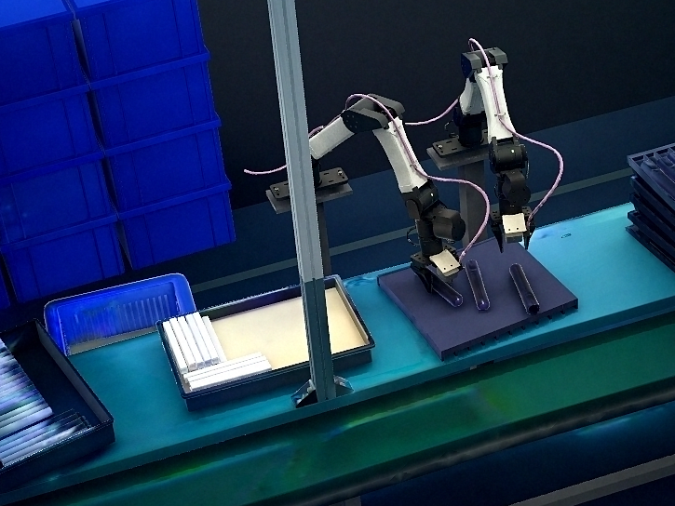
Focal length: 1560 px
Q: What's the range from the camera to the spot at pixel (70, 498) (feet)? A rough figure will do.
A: Around 12ft
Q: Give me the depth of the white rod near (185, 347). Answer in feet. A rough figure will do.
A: Around 12ft
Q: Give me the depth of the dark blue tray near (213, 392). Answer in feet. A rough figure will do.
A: Around 12ft
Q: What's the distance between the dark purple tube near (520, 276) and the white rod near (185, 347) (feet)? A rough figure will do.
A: Around 3ft
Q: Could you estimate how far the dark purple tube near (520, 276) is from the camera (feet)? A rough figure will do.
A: Around 13ft
